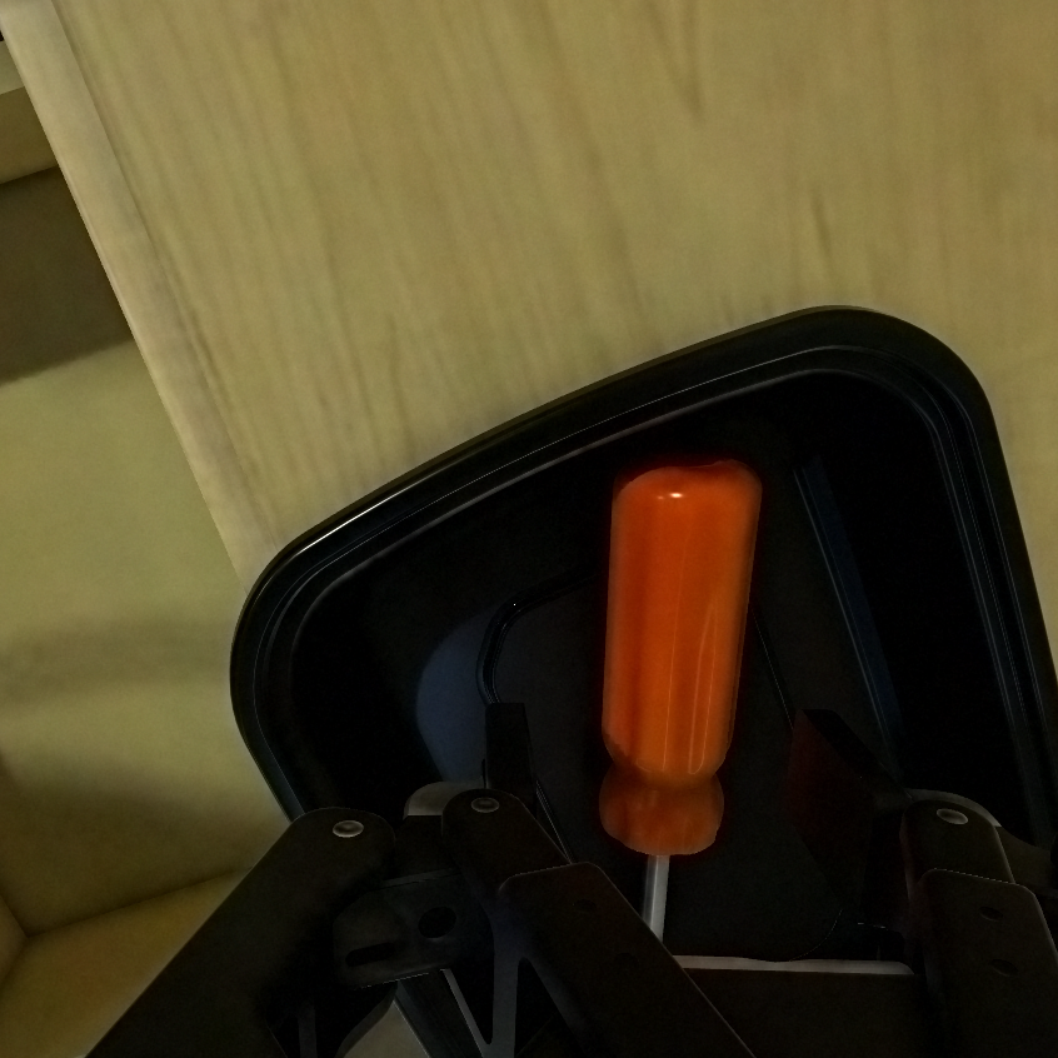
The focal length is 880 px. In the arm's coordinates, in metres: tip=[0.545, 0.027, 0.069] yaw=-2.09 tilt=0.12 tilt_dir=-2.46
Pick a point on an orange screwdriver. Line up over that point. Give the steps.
Orange screwdriver: at (679, 498)
Where the gripper would land: (622, 692)
Error right in the image ≈ 0.006 m
Error up in the image ≈ 0.045 m
Image right, in the arm's axes = (cos(yaw), sin(yaw)) = (cos(-2.09), sin(-2.09)) = (-0.496, -0.868)
Image up, in the arm's axes = (-sin(yaw), cos(yaw)) = (0.868, -0.496)
Move = error right · image right + error up · image up = 0.006 · (-0.496, -0.868) + 0.045 · (0.868, -0.496) = (0.036, -0.028) m
Goal = tip + move = (0.545, 0.027) + (0.036, -0.028) = (0.581, -0.001) m
Length of the move = √(0.036² + (-0.028)²) = 0.046 m
Lined up already (within 0.02 m)? 0.046 ≥ 0.02, so no
